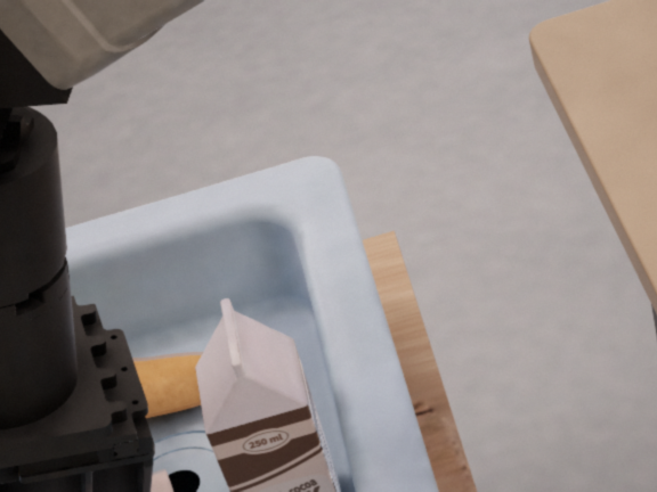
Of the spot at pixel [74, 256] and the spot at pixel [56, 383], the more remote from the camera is the spot at pixel [74, 256].
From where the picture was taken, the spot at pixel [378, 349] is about 76.0 cm away.
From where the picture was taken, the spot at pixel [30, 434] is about 67.4 cm away.
